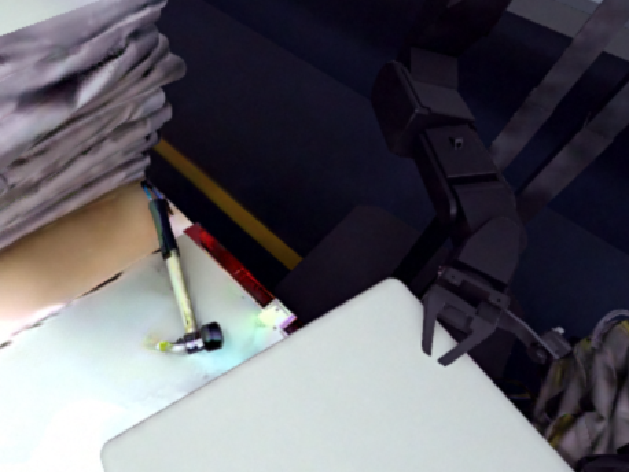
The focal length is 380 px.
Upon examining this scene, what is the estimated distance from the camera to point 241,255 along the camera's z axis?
141.2 cm

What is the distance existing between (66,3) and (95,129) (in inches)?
5.99

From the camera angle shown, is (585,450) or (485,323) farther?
(585,450)

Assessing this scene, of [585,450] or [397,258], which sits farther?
[397,258]

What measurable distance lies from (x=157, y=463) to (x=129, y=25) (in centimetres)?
48.6

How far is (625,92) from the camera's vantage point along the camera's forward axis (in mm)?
638

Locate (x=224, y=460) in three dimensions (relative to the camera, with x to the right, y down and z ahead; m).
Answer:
(-0.088, 0.210, 0.350)

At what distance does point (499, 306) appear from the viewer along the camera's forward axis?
0.408 metres

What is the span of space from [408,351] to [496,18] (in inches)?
18.94

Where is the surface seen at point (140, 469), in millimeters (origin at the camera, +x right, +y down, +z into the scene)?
(-167, 221, 341)

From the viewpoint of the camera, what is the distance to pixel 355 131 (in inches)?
84.79

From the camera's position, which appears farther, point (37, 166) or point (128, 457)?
point (37, 166)

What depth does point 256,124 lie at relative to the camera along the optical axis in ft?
6.464

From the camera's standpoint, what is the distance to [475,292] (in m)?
0.426

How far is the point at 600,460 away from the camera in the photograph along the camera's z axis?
405mm

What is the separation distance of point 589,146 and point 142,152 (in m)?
0.733

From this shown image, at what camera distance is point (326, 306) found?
1.090m
